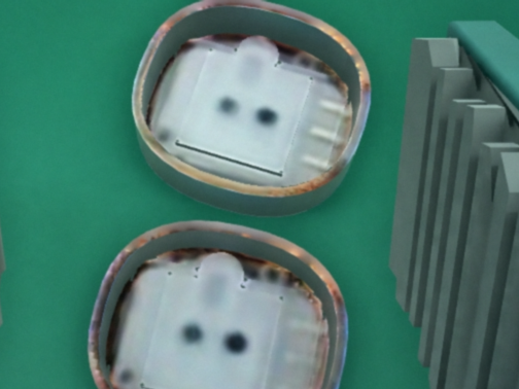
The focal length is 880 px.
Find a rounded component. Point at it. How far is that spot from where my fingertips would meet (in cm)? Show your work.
Where the fingertips would meet: pixel (201, 155), depth ≈ 8.1 cm
Rounded component: pixel (185, 366), depth ≈ 10.2 cm
Forward = object depth - fingertip depth = 10.2 - 8.1 = 2.1 cm
Right of the fingertips ≈ -0.2 cm
Down from the fingertips ≈ 2.3 cm
Straight-line distance = sqrt(forward^2 + right^2 + down^2) = sqrt(2.1^2 + (-0.2)^2 + 2.3^2) = 3.1 cm
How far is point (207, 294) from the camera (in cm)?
10.4
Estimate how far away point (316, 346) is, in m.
0.104
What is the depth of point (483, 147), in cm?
5.5
